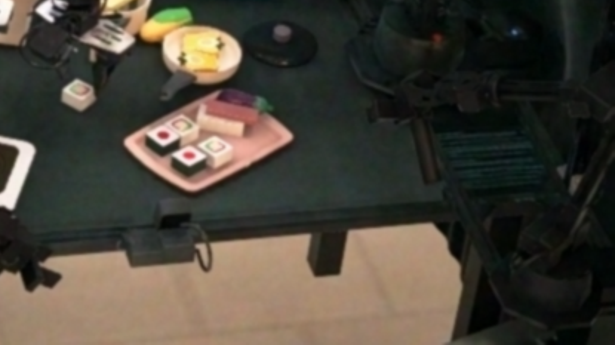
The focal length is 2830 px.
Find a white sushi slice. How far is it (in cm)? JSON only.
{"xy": [180, 122], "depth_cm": 406.4}
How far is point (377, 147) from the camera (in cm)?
410.4
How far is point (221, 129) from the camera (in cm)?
408.7
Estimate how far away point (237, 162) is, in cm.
404.0
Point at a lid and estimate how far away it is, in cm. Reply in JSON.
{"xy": [267, 36], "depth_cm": 427.5}
